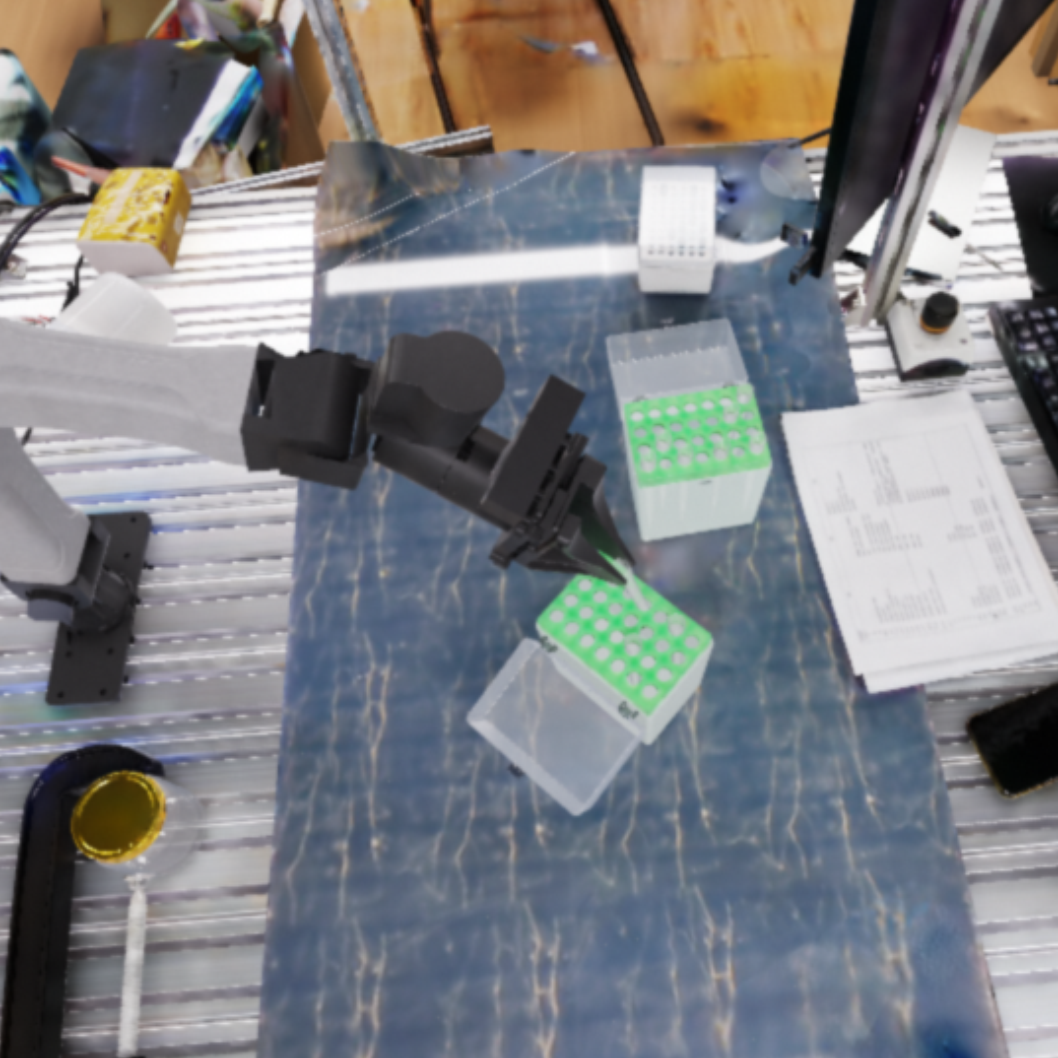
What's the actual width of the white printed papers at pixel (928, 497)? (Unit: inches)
8.5in.
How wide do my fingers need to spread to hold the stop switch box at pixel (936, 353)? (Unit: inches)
3.2in.
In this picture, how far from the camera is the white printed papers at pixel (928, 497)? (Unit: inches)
39.7in.
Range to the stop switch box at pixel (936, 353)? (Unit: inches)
40.8in.
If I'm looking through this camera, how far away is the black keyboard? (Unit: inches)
42.2in.
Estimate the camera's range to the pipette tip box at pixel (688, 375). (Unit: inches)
39.0in.
